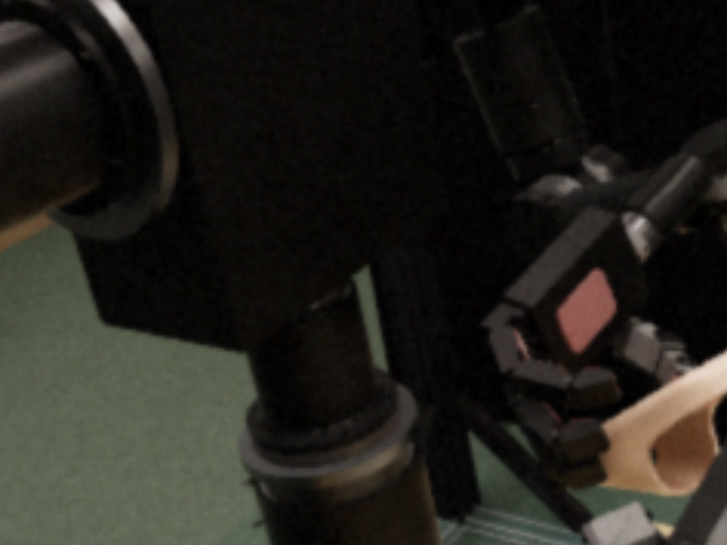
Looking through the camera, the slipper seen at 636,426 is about 96.4 centimeters away.
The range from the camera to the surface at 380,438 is 114.8 centimeters.
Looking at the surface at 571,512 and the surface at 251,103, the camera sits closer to the surface at 251,103.
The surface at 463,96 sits 261.6 centimeters from the camera.
